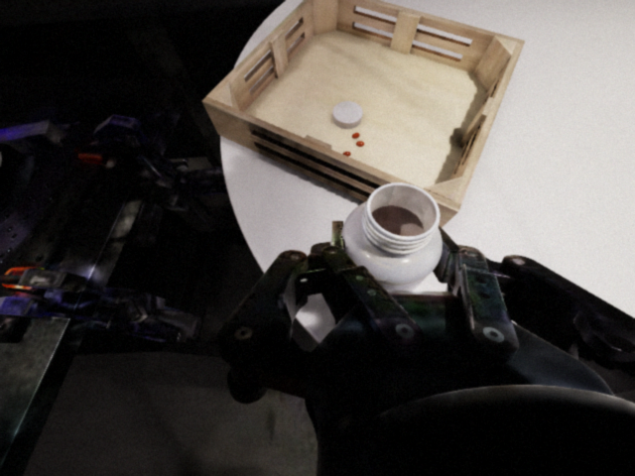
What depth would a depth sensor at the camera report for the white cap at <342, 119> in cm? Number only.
32.0
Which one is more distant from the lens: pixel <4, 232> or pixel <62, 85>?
pixel <62, 85>
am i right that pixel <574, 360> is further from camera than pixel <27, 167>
No.
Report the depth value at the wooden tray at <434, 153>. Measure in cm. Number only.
30.9
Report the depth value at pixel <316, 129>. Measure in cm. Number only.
32.7
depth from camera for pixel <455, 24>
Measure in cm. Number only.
32.8
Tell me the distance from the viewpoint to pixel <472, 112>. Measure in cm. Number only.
33.4
